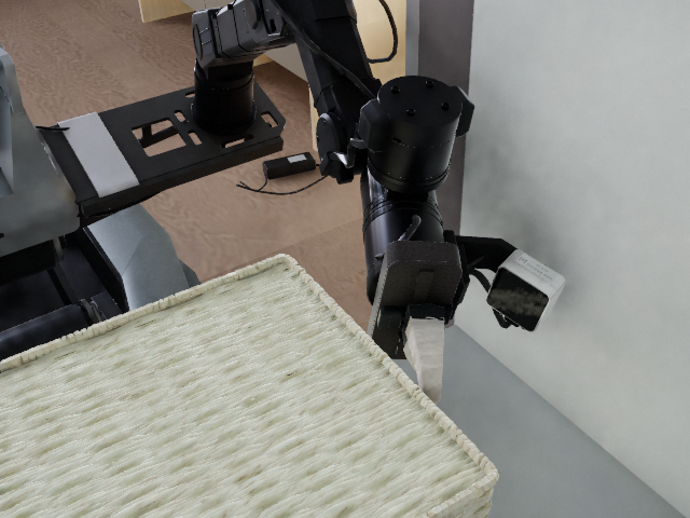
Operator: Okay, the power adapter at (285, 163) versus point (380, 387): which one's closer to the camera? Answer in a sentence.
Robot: Weighing the power adapter at (285, 163) against point (380, 387) for camera distance, the nearer is point (380, 387).
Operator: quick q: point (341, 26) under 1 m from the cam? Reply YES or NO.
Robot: YES.
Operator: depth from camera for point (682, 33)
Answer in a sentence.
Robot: The scene depth at point (682, 33) is 0.436 m.
